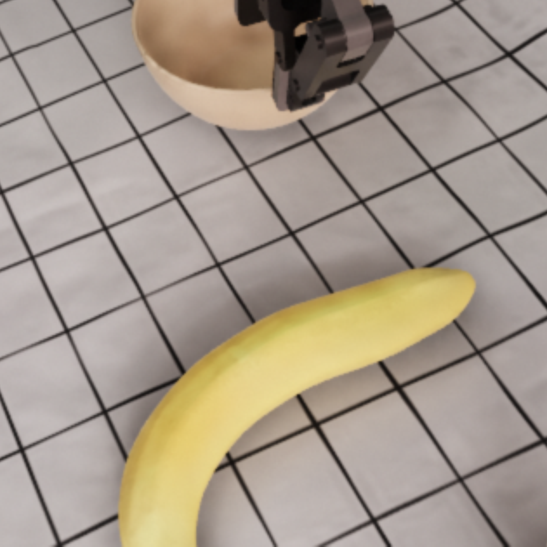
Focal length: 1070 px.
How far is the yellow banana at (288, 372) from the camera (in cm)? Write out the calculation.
Physical size ~ 16.0 cm
Edge pixels: (118, 522), (404, 271)
Size in the image = sqrt((404 - 118)**2 + (522 - 271)**2) = 381 px
Depth = focal length * physical size / size in the image = 1070 * 16.0 / 381 = 44.9 cm
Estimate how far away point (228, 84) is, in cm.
57.0
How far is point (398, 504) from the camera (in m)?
0.422
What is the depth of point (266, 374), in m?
0.433
